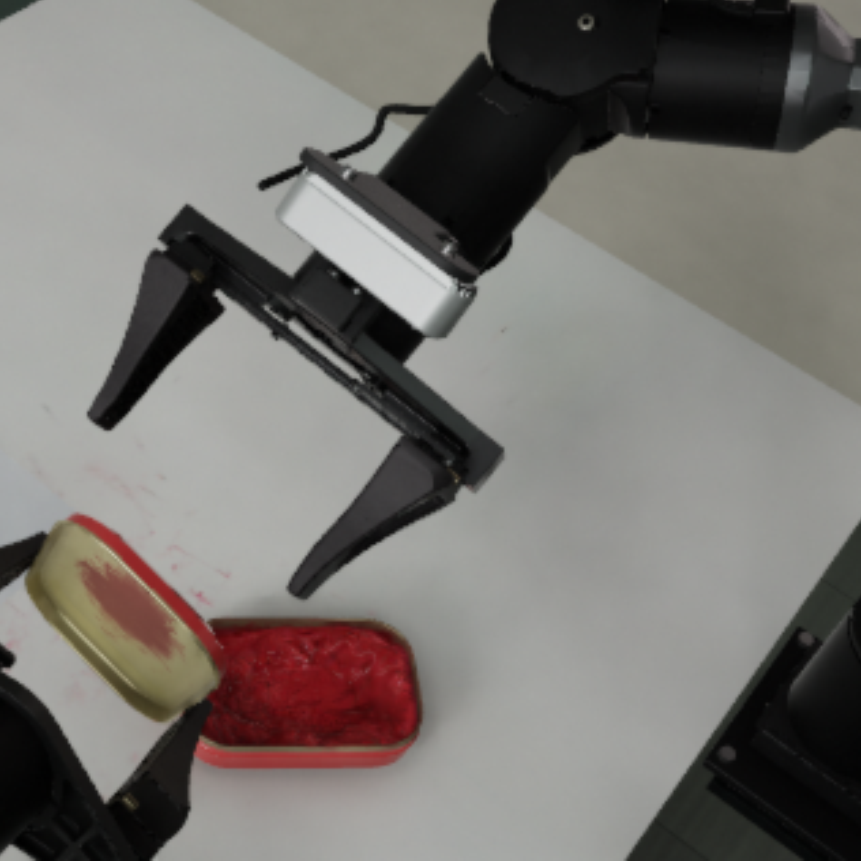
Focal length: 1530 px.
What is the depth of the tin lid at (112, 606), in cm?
59.2
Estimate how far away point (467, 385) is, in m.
1.03
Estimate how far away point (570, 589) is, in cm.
92.8
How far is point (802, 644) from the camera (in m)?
0.91
